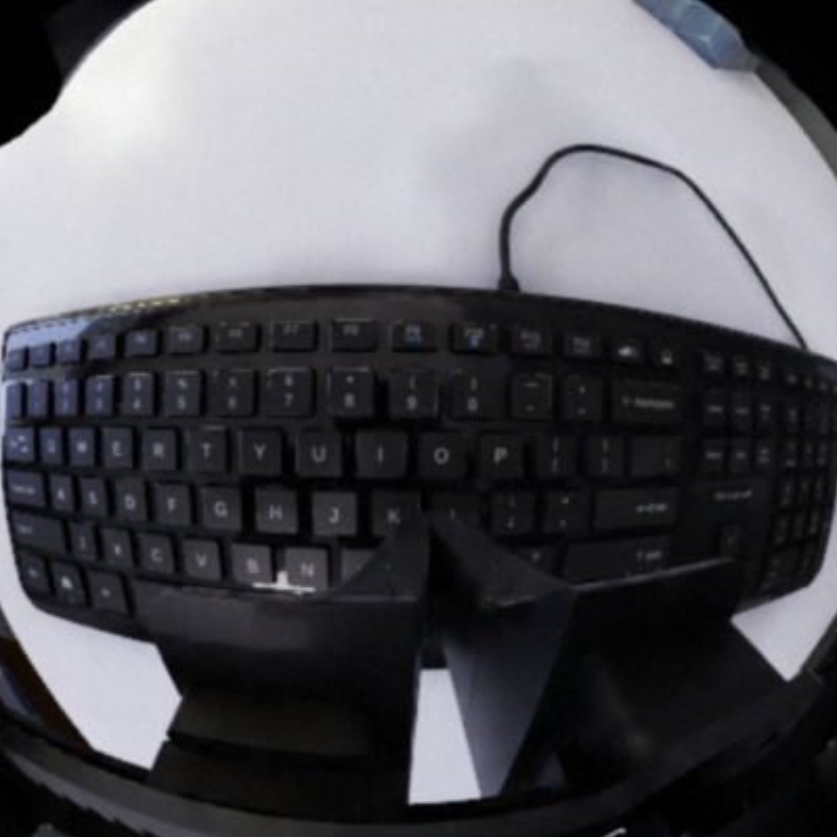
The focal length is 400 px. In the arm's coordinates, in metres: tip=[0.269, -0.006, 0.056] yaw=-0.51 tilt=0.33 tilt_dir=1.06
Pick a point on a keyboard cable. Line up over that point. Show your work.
Keyboard cable: pixel (598, 149)
Spot straight below the gripper: (418, 519)
Gap right in the picture ≈ 0.092 m
Gap up in the picture ≈ 0.167 m
Picture right, in the arm's axes = (cos(yaw), sin(yaw)) = (cos(-0.51), sin(-0.51)) = (0.873, -0.488)
Picture up, in the arm's axes = (-sin(yaw), cos(yaw)) = (0.488, 0.873)
Move = gap right * picture right + gap up * picture up = 0.092 * (0.873, -0.488) + 0.167 * (0.488, 0.873) = (0.162, 0.101) m
Goal = tip + move = (0.269, -0.006) + (0.162, 0.101) = (0.431, 0.095) m
Length of the move = sqrt(0.162^2 + 0.101^2) = 0.191 m
Lined up before moving (within 0.02 m)? 0.191 >= 0.02, so no
